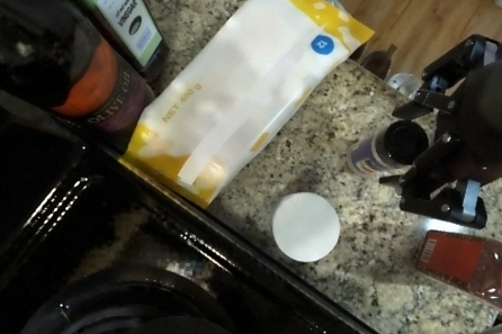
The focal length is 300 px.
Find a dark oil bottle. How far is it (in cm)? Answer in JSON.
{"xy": [89, 78], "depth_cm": 23.5}
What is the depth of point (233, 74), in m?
0.34
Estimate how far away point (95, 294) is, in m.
0.30
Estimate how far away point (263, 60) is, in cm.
34.3
